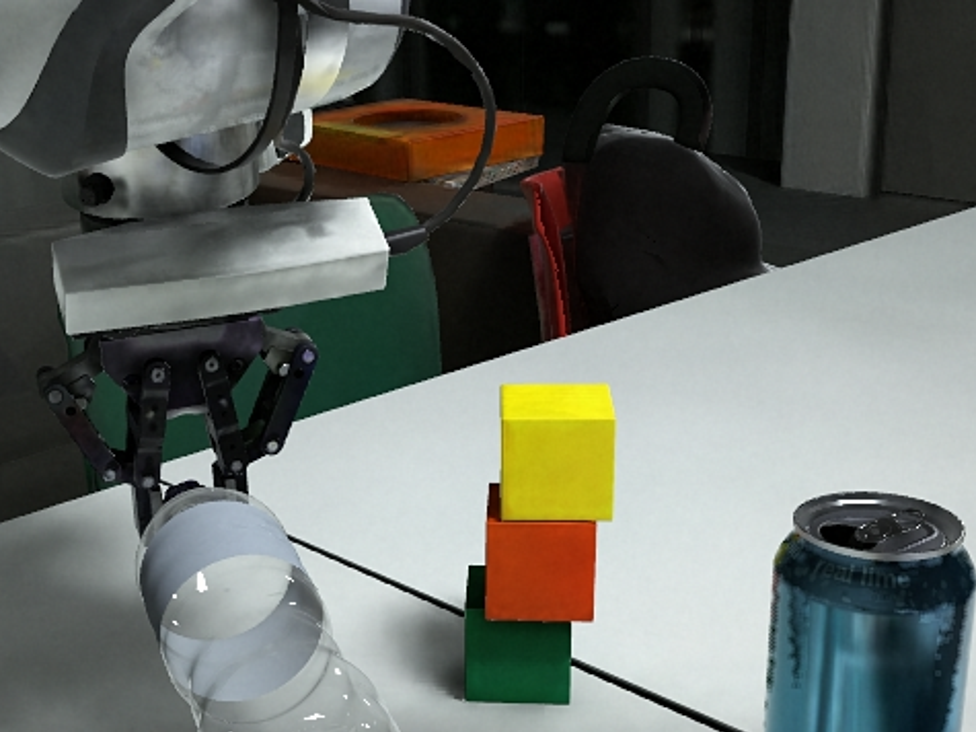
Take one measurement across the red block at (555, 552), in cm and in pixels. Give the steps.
True size ≈ 4.9 cm
Edges: (485, 551), (595, 554)
Apparent size = sqrt((595 - 485)^2 + (554 - 551)^2) = 110 px
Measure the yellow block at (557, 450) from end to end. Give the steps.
True size ≈ 6.5 cm
Edges: (557, 385), (557, 520)
Apparent size = 520 - 385 = 135 px
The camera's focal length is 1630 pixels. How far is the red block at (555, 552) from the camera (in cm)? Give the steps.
Distance from the camera = focal length * true size / apparent size = 1630 * 4.9 / 110 = 72.6 cm
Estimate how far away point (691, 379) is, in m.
1.225
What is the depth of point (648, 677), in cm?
79.7
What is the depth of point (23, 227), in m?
2.277
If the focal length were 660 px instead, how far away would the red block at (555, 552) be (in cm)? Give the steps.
Distance from the camera = focal length * true size / apparent size = 660 * 4.9 / 110 = 29.4 cm
